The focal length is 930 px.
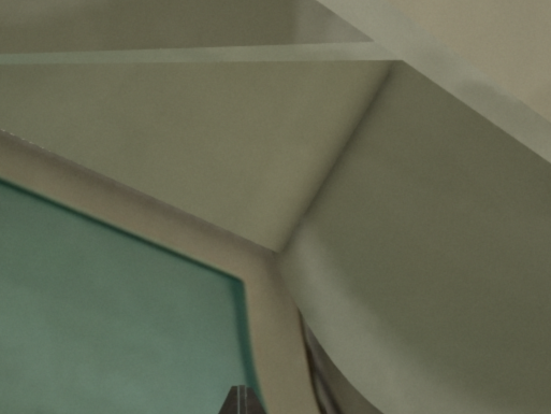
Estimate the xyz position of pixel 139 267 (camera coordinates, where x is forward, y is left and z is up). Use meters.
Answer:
(0.479, 0.071, -0.031)

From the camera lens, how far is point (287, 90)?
1.688 ft

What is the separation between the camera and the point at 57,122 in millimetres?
453

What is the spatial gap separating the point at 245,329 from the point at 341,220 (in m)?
0.082

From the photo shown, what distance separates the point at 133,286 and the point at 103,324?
0.036 m

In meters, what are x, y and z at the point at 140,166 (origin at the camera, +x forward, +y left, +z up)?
(0.486, 0.071, 0.022)

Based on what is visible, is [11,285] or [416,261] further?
[416,261]

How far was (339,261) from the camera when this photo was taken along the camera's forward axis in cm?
51.9

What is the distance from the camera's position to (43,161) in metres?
0.467

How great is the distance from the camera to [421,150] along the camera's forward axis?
50.4 cm

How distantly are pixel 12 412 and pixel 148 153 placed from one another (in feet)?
0.569

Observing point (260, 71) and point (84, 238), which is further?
point (260, 71)

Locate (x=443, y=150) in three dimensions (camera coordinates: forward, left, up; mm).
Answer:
(493, -88, 30)

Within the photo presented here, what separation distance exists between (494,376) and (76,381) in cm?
18.6

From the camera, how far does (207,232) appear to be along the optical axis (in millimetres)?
536

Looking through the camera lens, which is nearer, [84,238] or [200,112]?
[84,238]

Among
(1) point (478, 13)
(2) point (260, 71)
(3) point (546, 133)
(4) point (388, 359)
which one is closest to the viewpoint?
(1) point (478, 13)

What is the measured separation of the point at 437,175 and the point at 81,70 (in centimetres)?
19.1

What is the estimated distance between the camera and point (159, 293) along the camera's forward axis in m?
0.480

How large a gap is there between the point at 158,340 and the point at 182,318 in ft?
0.086

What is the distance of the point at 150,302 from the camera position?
471 mm

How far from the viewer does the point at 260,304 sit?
21.18 inches

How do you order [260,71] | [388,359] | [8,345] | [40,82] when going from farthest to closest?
[260,71], [388,359], [40,82], [8,345]
